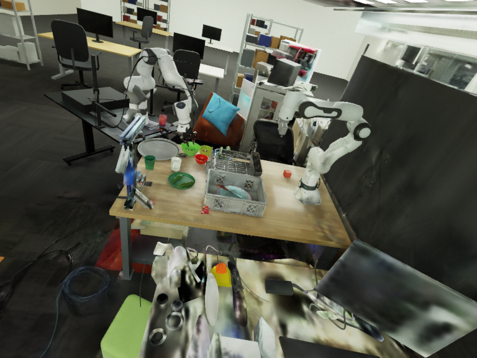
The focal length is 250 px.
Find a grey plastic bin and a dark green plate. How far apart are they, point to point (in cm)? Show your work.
Grey plastic bin: pixel (231, 179), depth ≈ 175.5 cm
Dark green plate: pixel (187, 176), depth ≈ 177.8 cm
Gap in the image plane ≈ 31.7 cm
Depth gap = 177.8 − 175.5 = 2.3 cm
Straight-line distance = √(gap in the image plane² + depth gap²) = √(31.7² + 2.3²) = 31.8 cm
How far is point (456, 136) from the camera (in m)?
1.116
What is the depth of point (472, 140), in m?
1.034
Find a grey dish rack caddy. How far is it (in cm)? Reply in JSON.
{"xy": [253, 168], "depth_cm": 179.0}
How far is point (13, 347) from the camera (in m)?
1.385
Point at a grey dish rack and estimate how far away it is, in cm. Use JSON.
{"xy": [231, 153], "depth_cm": 201.8}
